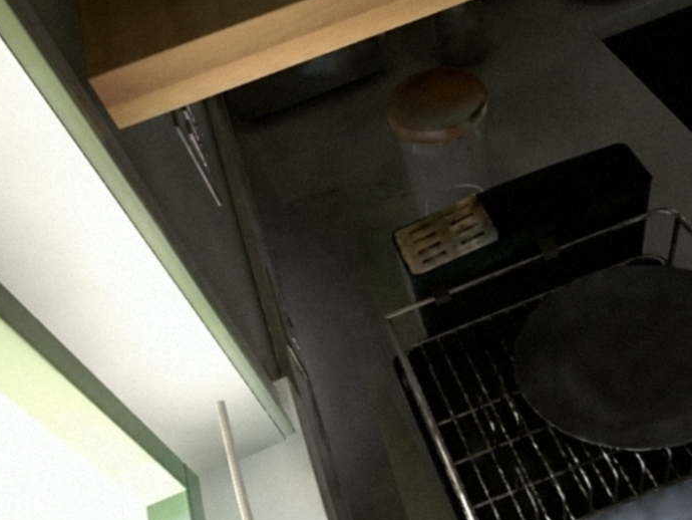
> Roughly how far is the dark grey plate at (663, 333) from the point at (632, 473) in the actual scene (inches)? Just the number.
5.6
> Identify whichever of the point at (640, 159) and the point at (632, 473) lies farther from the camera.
point at (640, 159)
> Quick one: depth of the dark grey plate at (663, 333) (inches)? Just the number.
26.4
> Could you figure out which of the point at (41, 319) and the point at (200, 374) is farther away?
point at (200, 374)
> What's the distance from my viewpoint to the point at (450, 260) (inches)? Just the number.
28.8
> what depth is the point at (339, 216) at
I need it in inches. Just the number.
42.3
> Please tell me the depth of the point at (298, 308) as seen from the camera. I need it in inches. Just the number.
38.7
